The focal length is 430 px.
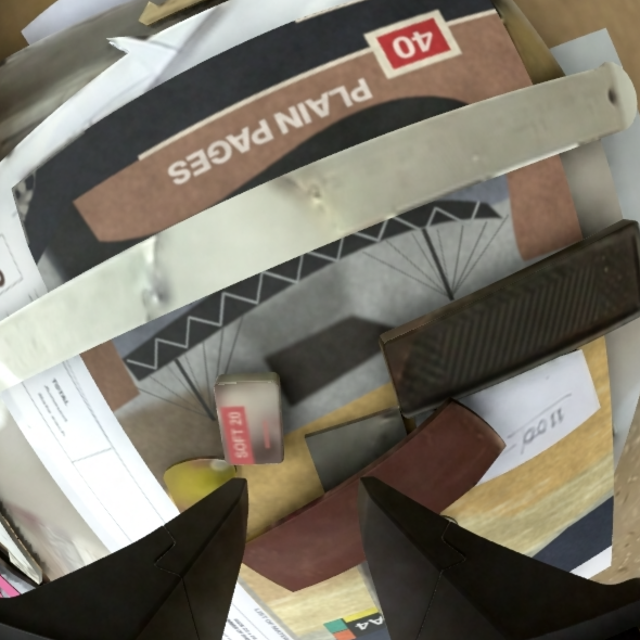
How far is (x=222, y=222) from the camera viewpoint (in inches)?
4.89

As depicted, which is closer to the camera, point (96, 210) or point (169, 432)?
point (96, 210)

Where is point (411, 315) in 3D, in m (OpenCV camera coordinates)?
(0.029, -0.002, 0.137)

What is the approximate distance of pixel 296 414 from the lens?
145 millimetres

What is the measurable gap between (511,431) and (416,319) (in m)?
0.063

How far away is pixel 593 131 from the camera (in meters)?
0.122

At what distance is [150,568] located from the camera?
0.055 m

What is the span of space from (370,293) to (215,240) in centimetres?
5.0

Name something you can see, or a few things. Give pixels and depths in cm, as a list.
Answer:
- notebook (154, 155): 11.8 cm
- eraser (258, 394): 13.3 cm
- silver metal ruler (146, 269): 12.6 cm

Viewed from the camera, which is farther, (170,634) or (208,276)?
(208,276)

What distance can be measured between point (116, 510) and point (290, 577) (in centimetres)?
7.9

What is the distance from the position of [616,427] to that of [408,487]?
11.5cm

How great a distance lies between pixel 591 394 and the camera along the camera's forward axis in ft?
0.495

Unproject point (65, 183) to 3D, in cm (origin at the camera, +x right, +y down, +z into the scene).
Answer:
(-8.1, -4.4, 11.8)

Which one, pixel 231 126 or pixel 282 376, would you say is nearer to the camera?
pixel 231 126

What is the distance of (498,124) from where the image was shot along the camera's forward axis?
0.120 meters

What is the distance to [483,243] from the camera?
0.433 feet

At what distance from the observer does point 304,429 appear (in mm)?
147
